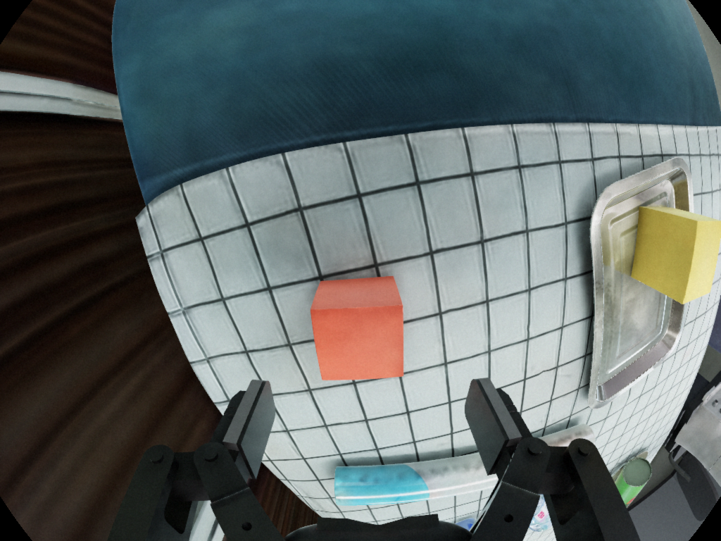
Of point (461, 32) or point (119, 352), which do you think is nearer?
point (461, 32)

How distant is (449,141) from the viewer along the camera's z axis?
0.555 ft

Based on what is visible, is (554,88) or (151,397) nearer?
(554,88)

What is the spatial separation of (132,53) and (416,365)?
1.163 feet

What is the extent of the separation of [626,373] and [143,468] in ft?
1.39

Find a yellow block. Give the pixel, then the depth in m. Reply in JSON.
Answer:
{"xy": [675, 264], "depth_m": 0.140}

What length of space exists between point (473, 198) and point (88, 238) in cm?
33.7

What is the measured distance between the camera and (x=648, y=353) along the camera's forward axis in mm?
228

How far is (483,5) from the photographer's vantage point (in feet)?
0.45

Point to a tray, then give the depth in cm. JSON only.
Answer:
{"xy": [628, 334], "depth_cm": 21.9}

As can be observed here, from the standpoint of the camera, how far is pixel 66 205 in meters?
0.17

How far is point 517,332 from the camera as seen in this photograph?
0.704 feet

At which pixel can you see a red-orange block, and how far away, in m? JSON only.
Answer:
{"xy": [365, 340], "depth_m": 0.161}

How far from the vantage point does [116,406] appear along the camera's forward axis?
152 millimetres

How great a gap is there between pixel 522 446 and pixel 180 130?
0.845 ft

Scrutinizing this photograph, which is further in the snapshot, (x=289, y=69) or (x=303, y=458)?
(x=303, y=458)

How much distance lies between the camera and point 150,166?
173mm

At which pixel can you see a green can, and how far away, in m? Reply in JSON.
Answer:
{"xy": [631, 461], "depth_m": 0.300}

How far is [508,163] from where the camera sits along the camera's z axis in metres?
0.17

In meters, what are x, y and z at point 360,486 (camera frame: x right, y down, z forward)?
(0.000, 0.208, 0.229)

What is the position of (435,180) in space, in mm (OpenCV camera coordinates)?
(48, -58, 178)
